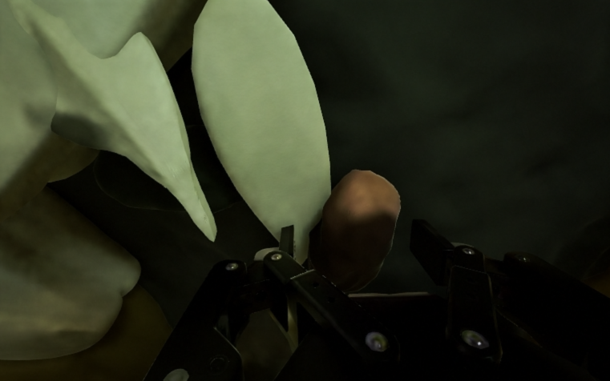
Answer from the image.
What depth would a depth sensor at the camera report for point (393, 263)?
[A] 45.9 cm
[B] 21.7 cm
[B]
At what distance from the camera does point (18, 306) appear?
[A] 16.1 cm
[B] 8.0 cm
[A]
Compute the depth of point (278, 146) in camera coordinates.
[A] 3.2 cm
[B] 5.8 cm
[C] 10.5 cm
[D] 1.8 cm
[C]
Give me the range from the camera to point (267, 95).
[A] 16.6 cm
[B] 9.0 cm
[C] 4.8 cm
[B]
